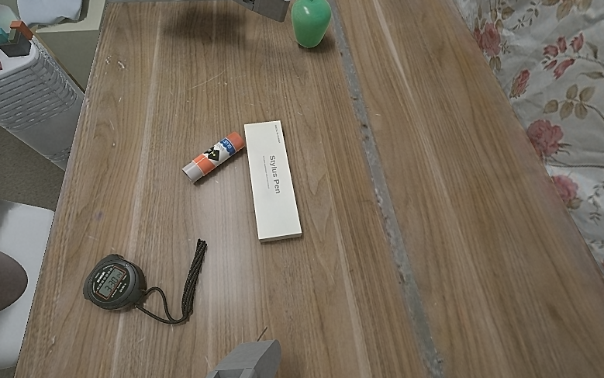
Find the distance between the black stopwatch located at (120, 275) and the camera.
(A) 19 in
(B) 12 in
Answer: B
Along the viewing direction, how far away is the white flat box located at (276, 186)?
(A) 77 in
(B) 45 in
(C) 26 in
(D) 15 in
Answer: D
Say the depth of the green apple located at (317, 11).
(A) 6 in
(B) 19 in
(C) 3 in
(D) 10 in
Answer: B
